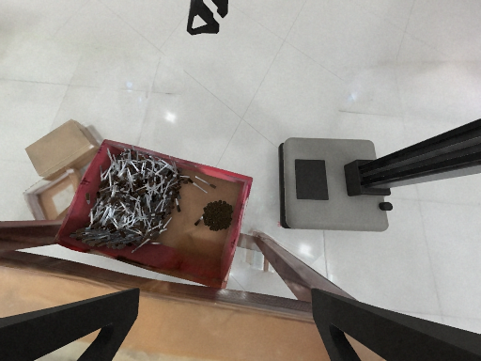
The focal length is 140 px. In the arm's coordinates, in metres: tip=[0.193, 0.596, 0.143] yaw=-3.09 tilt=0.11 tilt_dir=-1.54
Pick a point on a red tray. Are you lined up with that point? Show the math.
Red tray: pixel (182, 248)
Going straight down, the gripper lands at: (236, 235)
Error right in the picture: about -0.121 m
Error up in the picture: about -0.033 m
Picture right, in the arm's axes = (cos(yaw), sin(yaw)) = (cos(-3.09), sin(-3.09)) = (-0.999, -0.052)
Picture up, in the arm's axes = (-sin(yaw), cos(yaw)) = (0.052, -0.999)
Move = error right * picture right + error up * picture up = -0.121 * (-0.999, -0.052) + (-0.033) * (0.052, -0.999) = (0.119, 0.039) m
New position = tip + move = (0.193, 0.596) + (0.119, 0.039) = (0.312, 0.635) m
Length of the move = sqrt(0.119^2 + 0.039^2) = 0.125 m
Lined up (within 0.02 m)? 0.125 >= 0.02, so no
